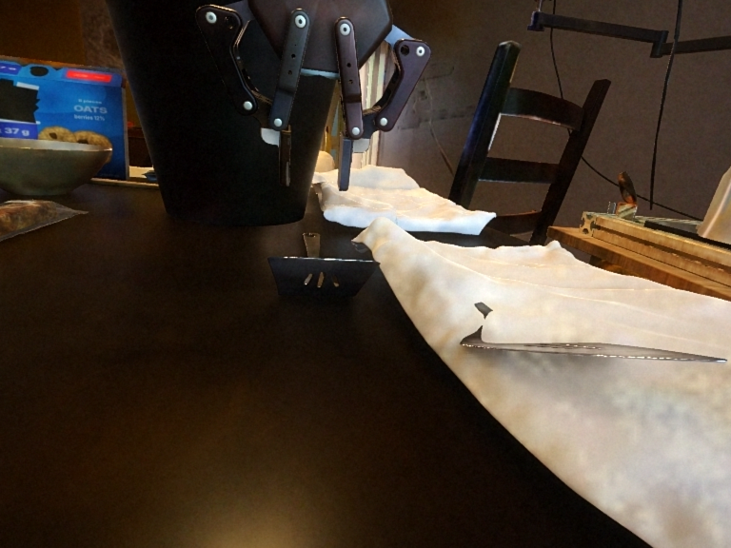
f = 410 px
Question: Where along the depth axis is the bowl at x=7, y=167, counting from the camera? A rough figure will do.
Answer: 0.49 m

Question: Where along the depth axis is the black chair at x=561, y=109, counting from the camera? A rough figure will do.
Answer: 0.84 m

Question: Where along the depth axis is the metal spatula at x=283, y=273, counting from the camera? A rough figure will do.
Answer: 0.22 m

